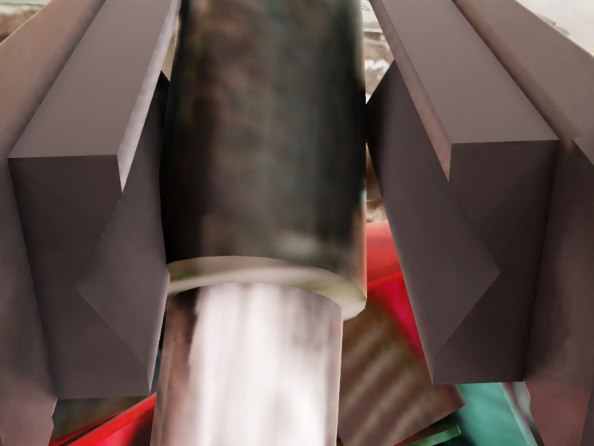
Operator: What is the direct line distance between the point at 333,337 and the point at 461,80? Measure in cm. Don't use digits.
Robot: three centimetres
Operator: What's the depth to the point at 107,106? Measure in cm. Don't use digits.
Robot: six centimetres
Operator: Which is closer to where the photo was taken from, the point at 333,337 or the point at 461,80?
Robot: the point at 461,80
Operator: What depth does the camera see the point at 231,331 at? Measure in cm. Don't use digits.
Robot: eight centimetres
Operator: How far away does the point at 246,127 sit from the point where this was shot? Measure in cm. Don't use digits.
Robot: eight centimetres
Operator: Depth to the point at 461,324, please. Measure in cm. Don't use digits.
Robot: seven centimetres
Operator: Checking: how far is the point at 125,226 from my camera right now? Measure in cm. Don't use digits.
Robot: eight centimetres
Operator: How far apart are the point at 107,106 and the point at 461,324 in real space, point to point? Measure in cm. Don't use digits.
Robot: three centimetres
